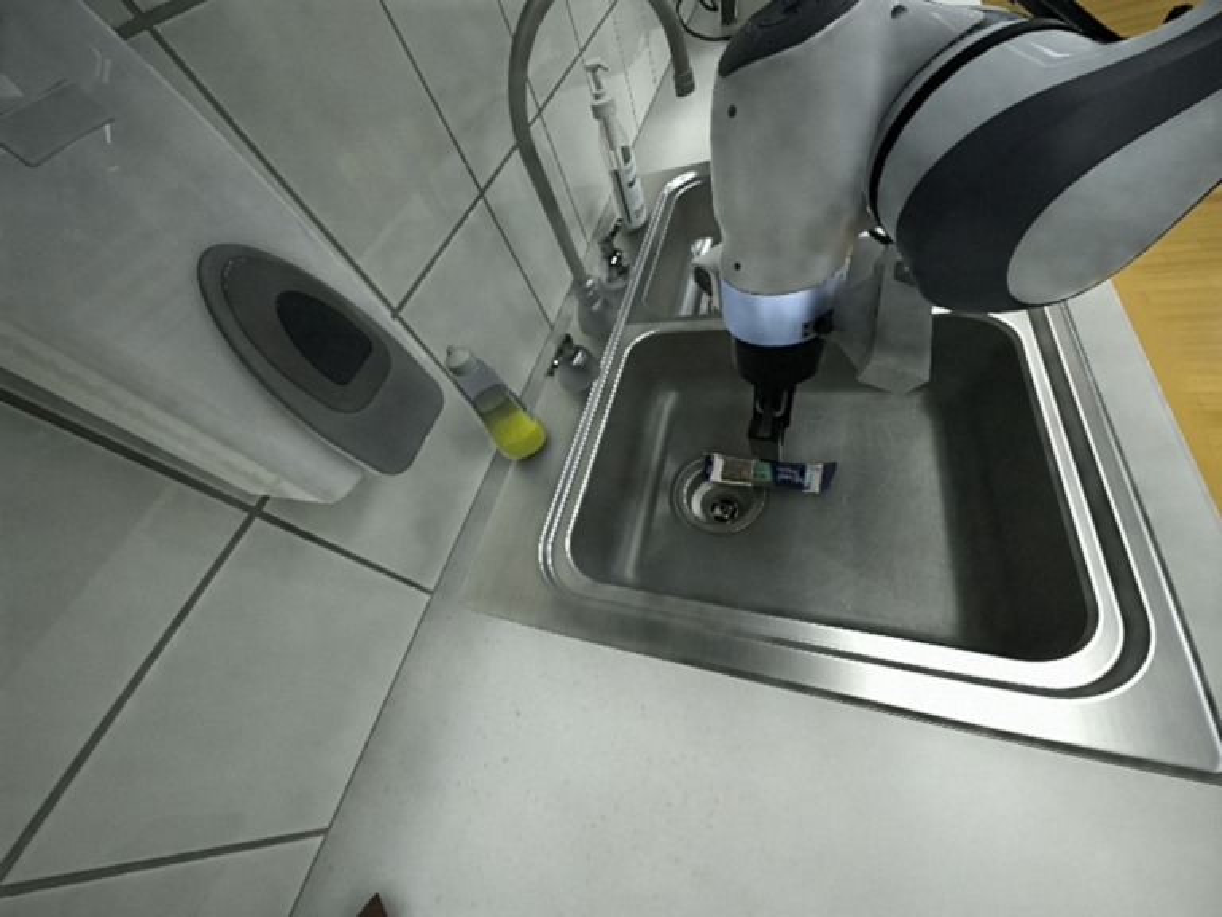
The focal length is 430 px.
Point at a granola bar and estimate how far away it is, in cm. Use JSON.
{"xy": [729, 468], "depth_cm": 56.8}
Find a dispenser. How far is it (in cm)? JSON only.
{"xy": [382, 394], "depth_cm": 26.5}
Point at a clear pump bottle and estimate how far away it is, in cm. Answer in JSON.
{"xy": [627, 185], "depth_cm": 66.8}
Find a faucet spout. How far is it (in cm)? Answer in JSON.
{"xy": [540, 179], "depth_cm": 46.1}
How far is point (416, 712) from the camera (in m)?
0.40
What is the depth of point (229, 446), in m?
0.22
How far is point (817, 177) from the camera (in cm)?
22.8
